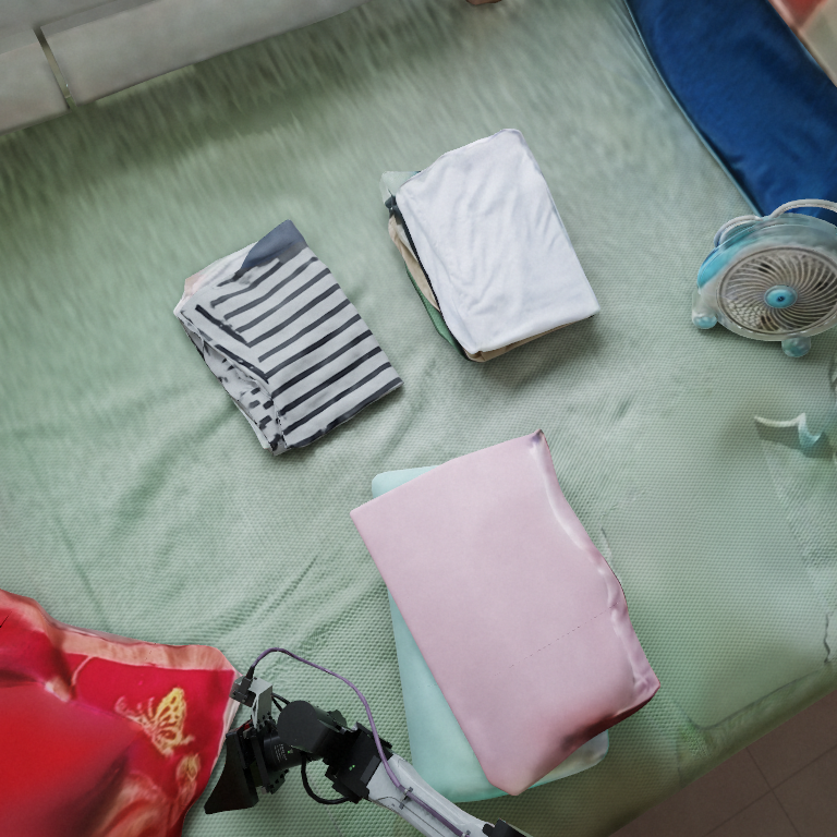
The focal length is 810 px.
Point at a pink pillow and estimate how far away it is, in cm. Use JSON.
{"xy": [460, 555], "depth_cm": 117.1}
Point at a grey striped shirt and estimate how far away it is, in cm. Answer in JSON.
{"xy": [317, 349], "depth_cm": 137.7}
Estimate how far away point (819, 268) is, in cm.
130.1
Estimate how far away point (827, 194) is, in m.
1.492
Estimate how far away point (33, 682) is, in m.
1.135
